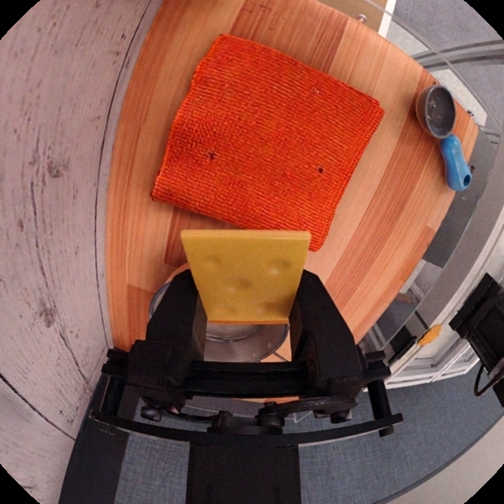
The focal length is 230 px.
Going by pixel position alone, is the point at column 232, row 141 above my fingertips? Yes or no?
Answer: yes
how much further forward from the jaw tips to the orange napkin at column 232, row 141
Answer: 0.057 metres
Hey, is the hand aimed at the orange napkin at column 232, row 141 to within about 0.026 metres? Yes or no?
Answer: no
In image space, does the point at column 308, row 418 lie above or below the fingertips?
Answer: below
